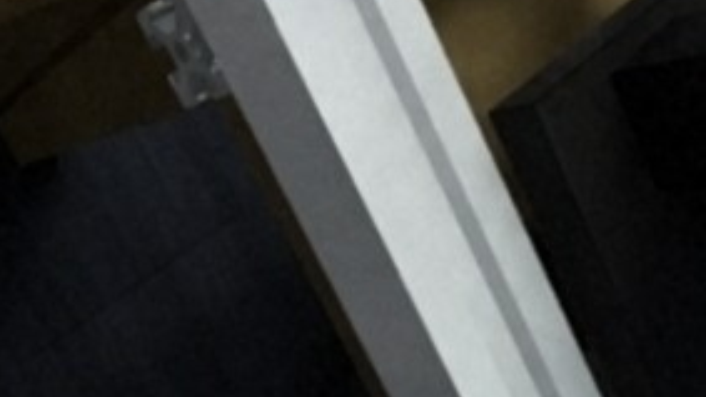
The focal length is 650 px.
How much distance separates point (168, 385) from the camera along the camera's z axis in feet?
2.01

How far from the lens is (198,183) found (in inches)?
24.96

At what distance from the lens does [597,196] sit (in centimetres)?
14.2

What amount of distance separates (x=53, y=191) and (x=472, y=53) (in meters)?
0.45

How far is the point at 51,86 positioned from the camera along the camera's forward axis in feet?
1.13

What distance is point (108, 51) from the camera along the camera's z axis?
261 mm

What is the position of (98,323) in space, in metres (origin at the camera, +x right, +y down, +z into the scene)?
(-0.233, 0.113, 0.572)

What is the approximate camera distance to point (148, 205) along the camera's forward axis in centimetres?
60.1

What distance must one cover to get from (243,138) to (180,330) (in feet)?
1.52

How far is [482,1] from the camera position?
21.9 centimetres

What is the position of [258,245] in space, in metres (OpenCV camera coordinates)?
(-0.103, 0.048, 0.676)

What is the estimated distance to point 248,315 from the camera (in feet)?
2.19

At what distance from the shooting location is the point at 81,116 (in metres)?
0.33

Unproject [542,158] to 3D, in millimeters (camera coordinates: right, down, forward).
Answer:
(37, -9, 137)
